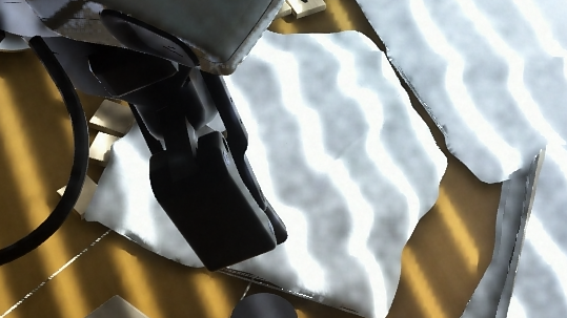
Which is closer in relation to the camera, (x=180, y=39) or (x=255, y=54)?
(x=180, y=39)

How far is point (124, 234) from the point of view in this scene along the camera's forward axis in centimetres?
82.3

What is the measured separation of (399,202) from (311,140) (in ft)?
0.195

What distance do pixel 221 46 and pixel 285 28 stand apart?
1.395 ft

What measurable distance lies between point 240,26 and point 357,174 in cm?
34.5

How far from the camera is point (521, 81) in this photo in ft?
2.945

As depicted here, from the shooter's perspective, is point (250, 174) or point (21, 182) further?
point (21, 182)

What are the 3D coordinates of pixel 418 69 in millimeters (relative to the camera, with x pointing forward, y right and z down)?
(898, 71, -47)

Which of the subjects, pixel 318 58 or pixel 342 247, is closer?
pixel 342 247

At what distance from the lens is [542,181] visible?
0.832m

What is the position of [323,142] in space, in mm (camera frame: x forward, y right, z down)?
(857, 20, -8)

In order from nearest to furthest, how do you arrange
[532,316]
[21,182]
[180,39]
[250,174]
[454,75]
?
[180,39] < [250,174] < [532,316] < [21,182] < [454,75]

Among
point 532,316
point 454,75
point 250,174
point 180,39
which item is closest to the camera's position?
point 180,39

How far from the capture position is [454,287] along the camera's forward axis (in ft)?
2.655

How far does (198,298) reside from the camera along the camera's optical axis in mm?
799

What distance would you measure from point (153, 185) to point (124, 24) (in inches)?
3.41

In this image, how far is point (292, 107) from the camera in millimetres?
872

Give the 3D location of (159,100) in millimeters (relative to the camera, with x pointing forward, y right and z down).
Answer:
(593, -43, -20)

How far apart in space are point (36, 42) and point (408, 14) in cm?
41.9

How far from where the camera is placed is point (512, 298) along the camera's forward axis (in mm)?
783

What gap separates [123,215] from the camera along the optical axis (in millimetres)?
821

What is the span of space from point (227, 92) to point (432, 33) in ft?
1.023

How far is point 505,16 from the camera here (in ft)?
3.053
